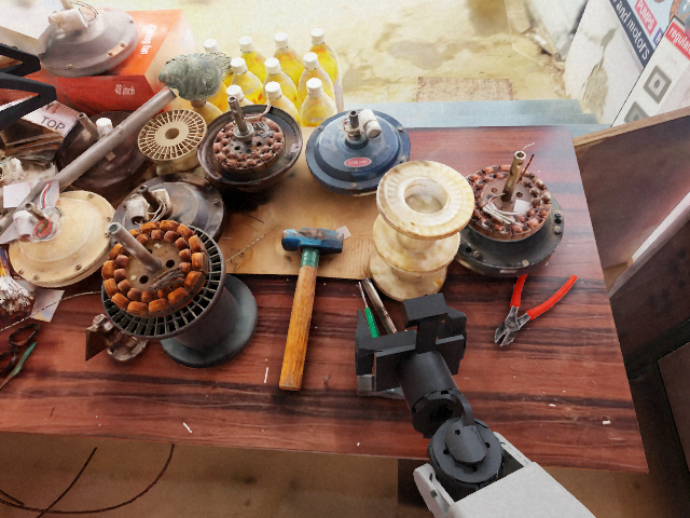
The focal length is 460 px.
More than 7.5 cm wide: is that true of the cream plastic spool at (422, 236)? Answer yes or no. yes
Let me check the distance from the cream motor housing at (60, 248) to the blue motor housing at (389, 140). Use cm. around 56 cm
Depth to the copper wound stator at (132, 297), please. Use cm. around 54 cm
